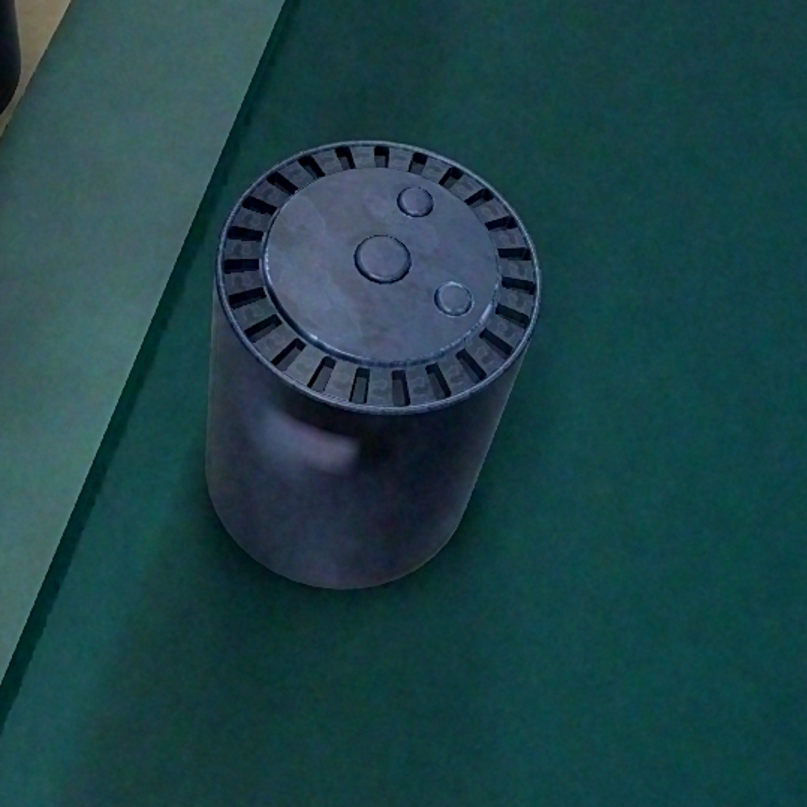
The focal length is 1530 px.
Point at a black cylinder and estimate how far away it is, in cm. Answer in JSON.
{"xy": [325, 485], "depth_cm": 29.1}
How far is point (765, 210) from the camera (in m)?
0.409
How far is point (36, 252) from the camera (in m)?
0.358
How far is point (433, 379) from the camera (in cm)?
27.3
